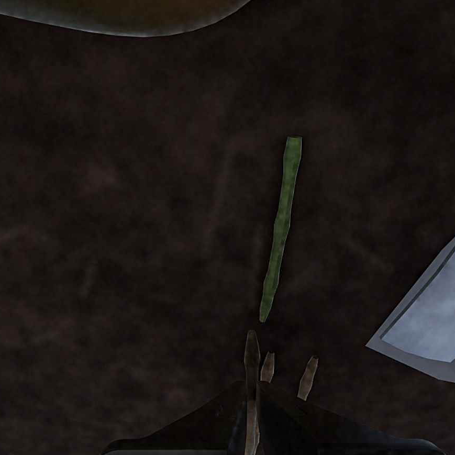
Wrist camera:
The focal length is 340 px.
sideways offset the cutting at (309, 370) vs gripper
Reply in plain English.
1.2 inches to the right to line up with the cutting at (309, 370).

sideways offset the long green stem at (277, 246) vs gripper
Reply in plain English.
0.4 inches to the right to line up with the long green stem at (277, 246).

need the TCP aimed at the long green stem at (277, 246), camera frame up or down? Tell me briefly.
It's up.

How much more must the gripper move forward for its fingers to be level with the cutting at (309, 370)? Tell me briefly.
About 1.2 inches along the axis.

Along the gripper's axis, how far is the long green stem at (277, 246) ahead of the jaws? Tell me briefly.
Estimated 0.4 inches.

